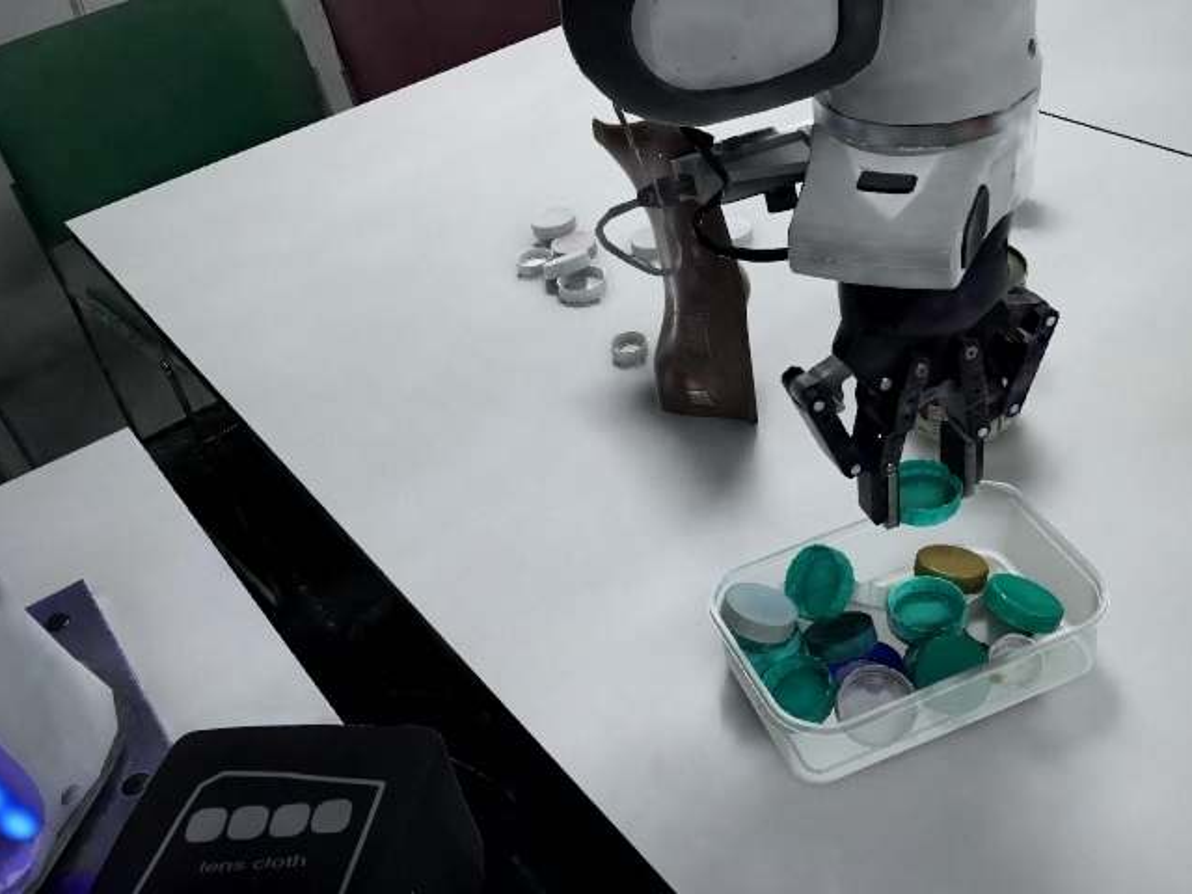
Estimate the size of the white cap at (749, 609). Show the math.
True size ≈ 3.8 cm
Endpoints: (722, 600), (794, 624)
Size in the image = √((794 - 722)² + (624 - 600)²) = 76 px
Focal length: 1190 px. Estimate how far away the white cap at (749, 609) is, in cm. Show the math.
Distance from the camera = focal length × true size / size in the image = 1190 × 3.8 / 76 = 59.5 cm
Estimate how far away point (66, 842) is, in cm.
55.5
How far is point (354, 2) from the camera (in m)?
1.80
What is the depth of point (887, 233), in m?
0.42
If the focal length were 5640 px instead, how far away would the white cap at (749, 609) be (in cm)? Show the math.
Distance from the camera = focal length × true size / size in the image = 5640 × 3.8 / 76 = 282.0 cm
